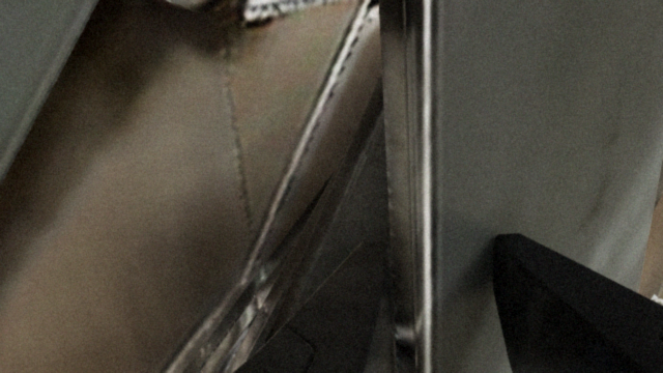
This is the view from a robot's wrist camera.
1. Which has more distance from the camera: the spot at x=378, y=368 or the spot at x=459, y=285? Format: JSON
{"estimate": "spot at x=459, y=285"}
2. How far does the camera sit from the spot at x=24, y=49? Answer in centimetres. Format: JSON
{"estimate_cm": 9.0}
3. Find the distance between the spot at x=626, y=290 and the camera. Answer in centimetres. Format: JSON
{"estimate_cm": 7.8}
